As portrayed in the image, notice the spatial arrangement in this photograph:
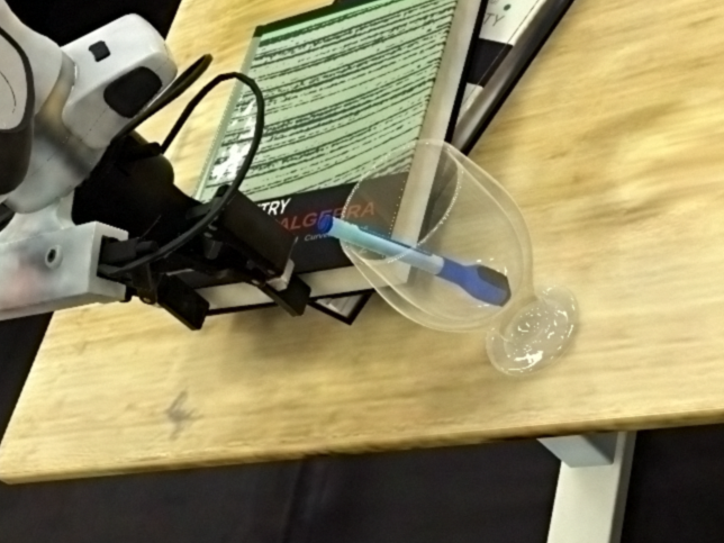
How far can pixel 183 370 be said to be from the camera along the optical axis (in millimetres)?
982

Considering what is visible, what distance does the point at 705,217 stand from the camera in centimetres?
76.2

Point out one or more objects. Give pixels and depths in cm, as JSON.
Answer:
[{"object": "glass", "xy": [471, 226], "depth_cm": 69.0}, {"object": "marker", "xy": [359, 233], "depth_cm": 71.7}]

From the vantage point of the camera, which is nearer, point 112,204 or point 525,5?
point 112,204

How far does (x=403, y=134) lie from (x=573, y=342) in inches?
7.40

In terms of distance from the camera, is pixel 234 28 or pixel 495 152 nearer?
pixel 495 152

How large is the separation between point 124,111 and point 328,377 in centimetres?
22.5

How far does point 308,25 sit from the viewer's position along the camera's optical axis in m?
1.013

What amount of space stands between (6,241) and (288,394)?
0.217 metres

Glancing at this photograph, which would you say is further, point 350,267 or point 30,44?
point 350,267

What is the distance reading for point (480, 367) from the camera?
2.643ft

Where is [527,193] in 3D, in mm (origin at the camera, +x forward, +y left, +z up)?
(861, -103, 48)

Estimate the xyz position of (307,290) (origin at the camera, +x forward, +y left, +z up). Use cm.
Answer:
(87.1, 3.4, -1.2)

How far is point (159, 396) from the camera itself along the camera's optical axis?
0.983 meters

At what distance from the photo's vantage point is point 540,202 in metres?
0.850

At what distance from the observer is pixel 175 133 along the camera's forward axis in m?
0.833

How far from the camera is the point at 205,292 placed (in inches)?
36.56

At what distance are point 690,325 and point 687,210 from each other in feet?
0.254
